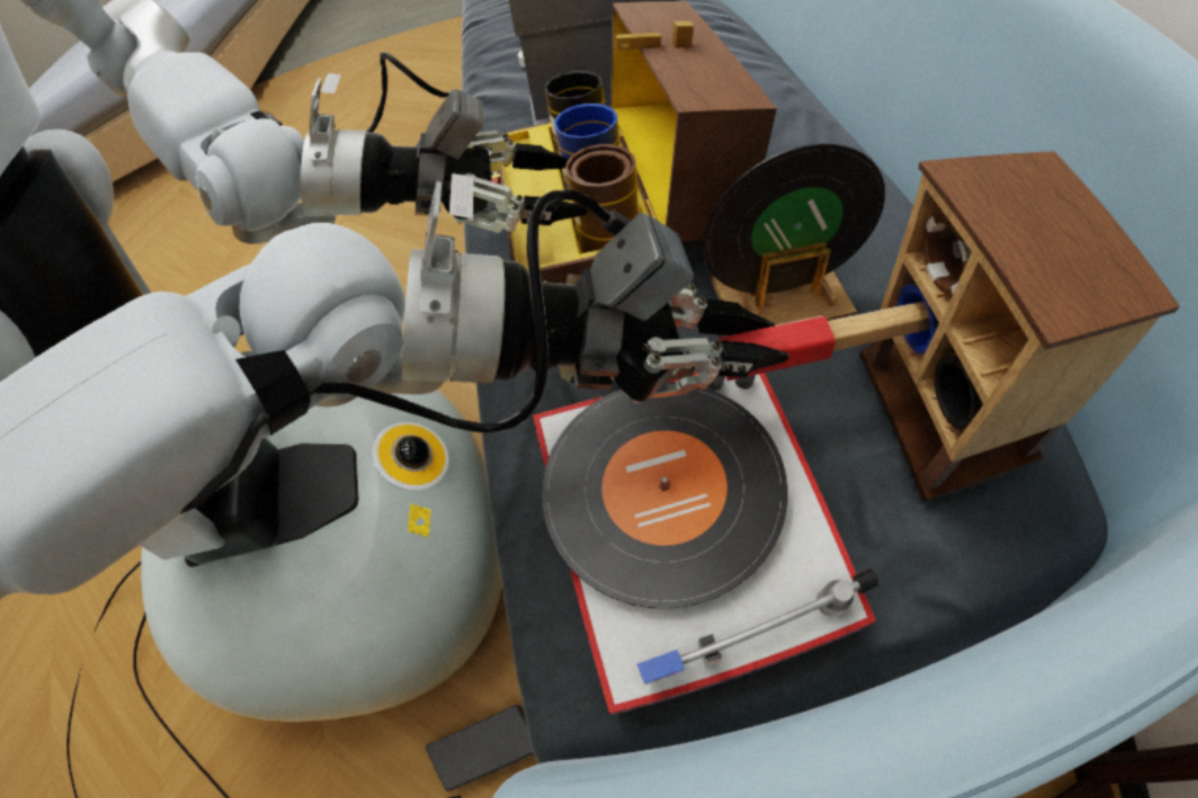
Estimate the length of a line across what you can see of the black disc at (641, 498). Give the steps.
True span ≈ 17.3 cm
Opposite edges: (541, 501), (787, 496)
Apparent span = √((787 − 541)² + (501 − 496)²) = 246 px
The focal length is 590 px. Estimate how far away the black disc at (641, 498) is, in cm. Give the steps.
Distance = focal length × true span / apparent span = 590 × 17.3 / 246 = 41.5 cm
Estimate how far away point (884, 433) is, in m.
0.490
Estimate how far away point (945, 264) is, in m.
0.377
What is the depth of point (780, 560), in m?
0.390
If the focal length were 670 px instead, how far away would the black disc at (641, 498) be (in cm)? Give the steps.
Distance = focal length × true span / apparent span = 670 × 17.3 / 246 = 47.1 cm
